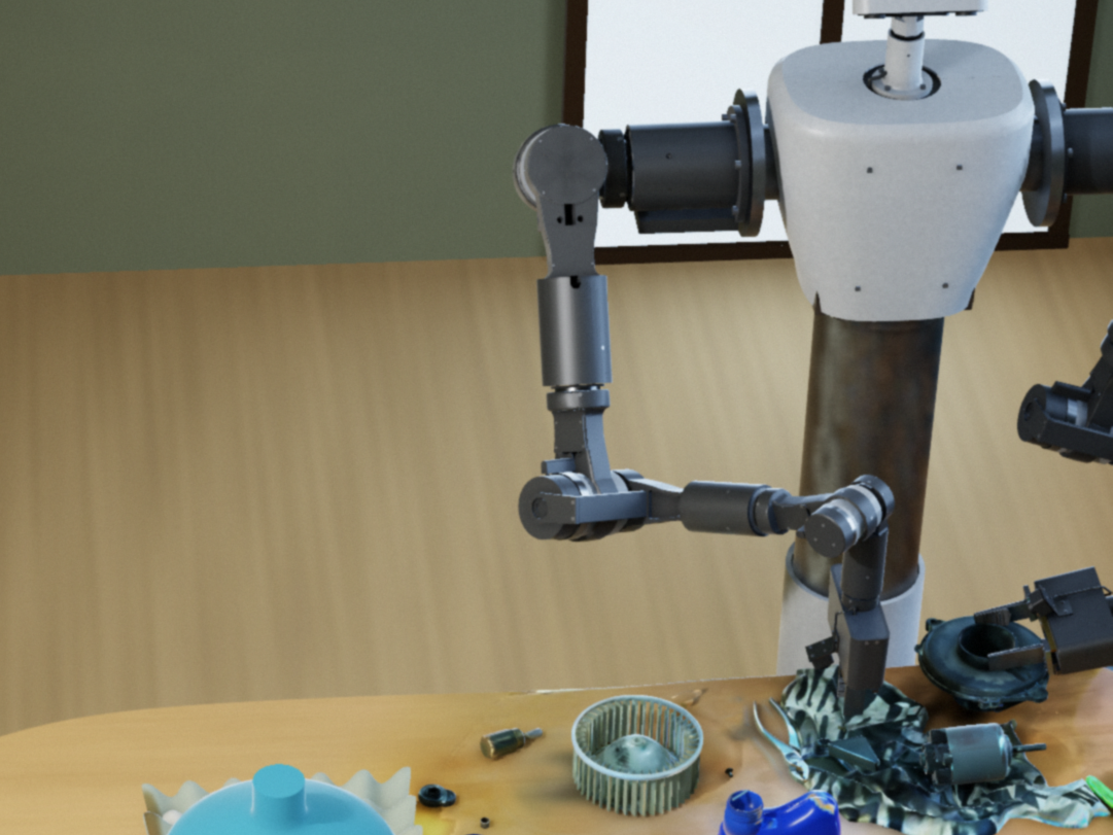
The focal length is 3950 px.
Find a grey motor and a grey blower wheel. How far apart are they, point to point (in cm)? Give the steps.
Grey motor: pixel (949, 746), depth ≈ 455.1 cm
Grey blower wheel: pixel (631, 760), depth ≈ 457.3 cm
Difference across the image ≈ 36.5 cm
Depth difference = 457.3 − 455.1 = 2.2 cm
Total distance = √(difference across the image² + depth difference²) = √(36.5² + 2.2²) = 36.6 cm
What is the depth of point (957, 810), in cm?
454.4
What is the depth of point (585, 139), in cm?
457.5
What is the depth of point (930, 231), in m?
4.643
